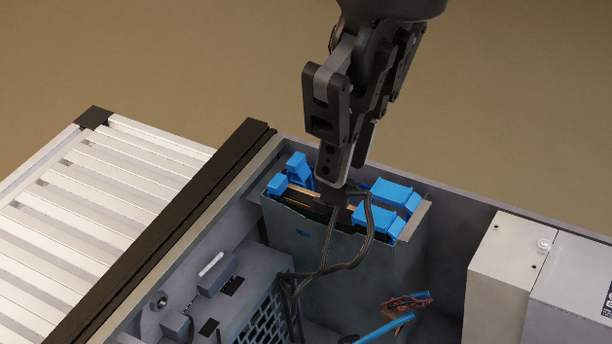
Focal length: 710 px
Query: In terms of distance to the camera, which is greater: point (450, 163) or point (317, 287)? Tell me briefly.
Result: Looks like point (450, 163).
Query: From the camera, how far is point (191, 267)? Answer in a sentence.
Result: I'd estimate 55.2cm.
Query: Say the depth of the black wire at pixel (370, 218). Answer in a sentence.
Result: It's about 46.6cm away.
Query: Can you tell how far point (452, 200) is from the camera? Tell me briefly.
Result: Roughly 54.0cm from the viewpoint.
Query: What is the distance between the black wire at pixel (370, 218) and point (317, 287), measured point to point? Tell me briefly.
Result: Approximately 15.8cm.
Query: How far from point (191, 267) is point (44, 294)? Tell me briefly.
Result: Roughly 25.4cm.
